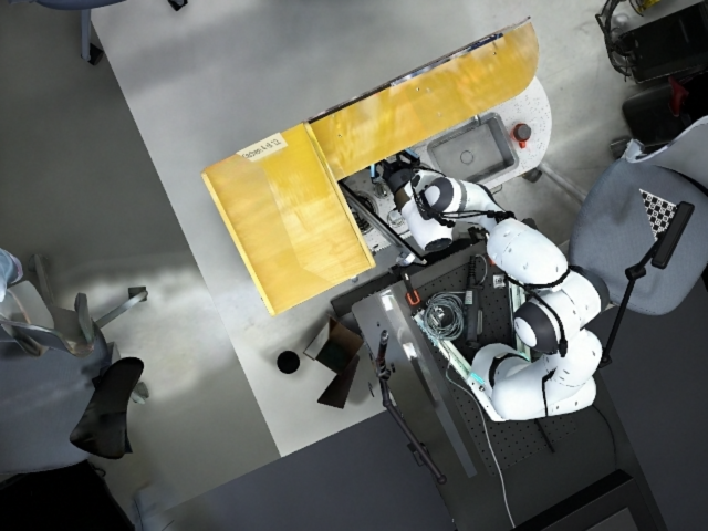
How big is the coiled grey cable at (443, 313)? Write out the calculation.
Real span ≈ 13.0 cm
Edge pixels: (443, 294), (443, 340)
Span in pixels = 340 − 294 = 46 px
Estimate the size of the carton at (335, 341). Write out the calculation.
Real span ≈ 15.4 cm
Edge pixels: (321, 363), (346, 326)
Span in pixels = √((346 − 321)² + (363 − 326)²) = 45 px
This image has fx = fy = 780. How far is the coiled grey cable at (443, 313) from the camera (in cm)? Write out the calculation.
Depth = focal length × real span / span in pixels = 780 × 13.0 / 46 = 220.4 cm
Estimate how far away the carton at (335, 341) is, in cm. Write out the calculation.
Depth = focal length × real span / span in pixels = 780 × 15.4 / 45 = 266.9 cm
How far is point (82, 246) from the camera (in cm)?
276.9
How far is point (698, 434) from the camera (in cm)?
316.5
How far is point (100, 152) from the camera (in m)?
2.763
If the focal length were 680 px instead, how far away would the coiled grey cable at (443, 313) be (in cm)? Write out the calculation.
Depth = focal length × real span / span in pixels = 680 × 13.0 / 46 = 192.2 cm
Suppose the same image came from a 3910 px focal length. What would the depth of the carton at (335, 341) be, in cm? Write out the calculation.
Depth = focal length × real span / span in pixels = 3910 × 15.4 / 45 = 1338.1 cm
